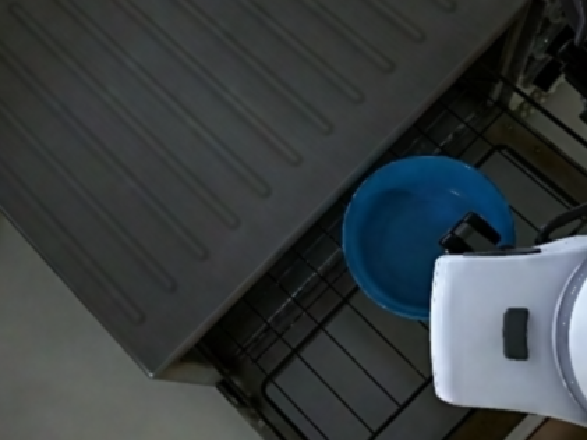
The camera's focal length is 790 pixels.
A string stretched from the surface at (410,14) to the surface at (27,195) would measure 28 centimetres.
The distance from the camera to the surface at (449,75) is 51 centimetres.
The estimated depth of the surface at (414,63) from the camera is 52 centimetres.
The 3D distance between the surface at (414,63) and the surface at (195,226) comes to 18 centimetres.
The distance from the camera to the surface at (410,14) is 52 centimetres.
The camera sees the surface at (241,213) at a depth of 51 centimetres.
From the viewpoint of this photo, the surface at (195,226) is 51 centimetres away.
